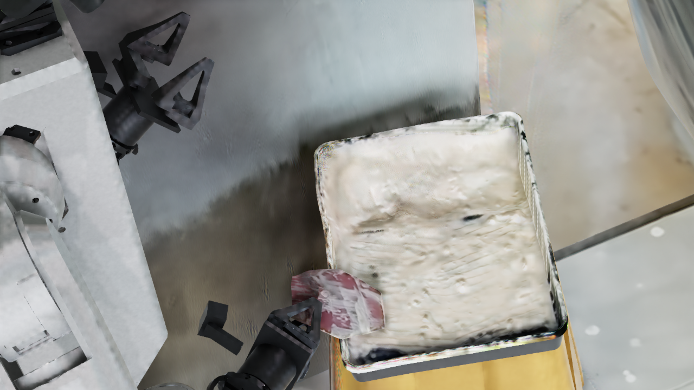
[request] What is the true 3D distance from the spot at (560,292) to the spot at (558,50)? Measure in meters. No need to be exact.
[reply] 1.2
[request] Camera-to-marbled pink slab located at (361,307) range? Measure in meters. No need to be exact.
[reply] 2.5
[request] Is the rectangular tray located at (476,356) set back farther from the camera than the spot at (558,50)? Write 1 for yes and 0 for no.
[reply] 0
[request] For my depth test, please say which of the spot at (103,110) and the spot at (290,270) is the farther object.
[reply] spot at (290,270)
[request] From the camera, how far is the spot at (327,309)? Measure in meters. No need to be exact.
[reply] 2.4
[request] Estimate the camera's range to the spot at (560,292). Measure in meters. No need to be exact.
[reply] 2.4
[request] How far is the spot at (289,175) from where the picture was taken? Measure in meters. No need to be exact.
[reply] 2.7
